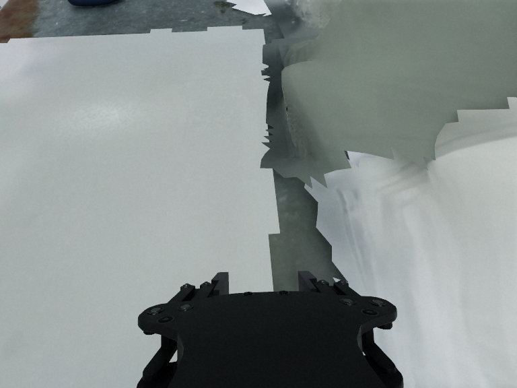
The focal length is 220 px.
How far past the fingertips, in the pointing direction, is the surface at (407, 192)? Tell me briefly.
Answer: 0.6 in ahead.
Give me the side offset to the surface at (429, 131), measured from the fingertips. Tell me briefly.
Answer: 4.9 in right, more or less.
The gripper should point straight at the surface at (407, 192). How far must it move in each in-plane direction? Tell me briefly.
Answer: Correction is 4.3 in right and 2.5 in up.
How much should the hand move in the plane normal to the approach direction to point right at the surface at (338, 247)? Tell me briefly.
Answer: 2.4 in right and 0.8 in up, roughly.
Let me know the depth of the surface at (338, 247). Tell me briefly.
Answer: 7.0 in from the camera.
In the image, to point at the surface at (429, 131), up or down for the end effector? Tell me briefly.
Answer: In the picture, up.
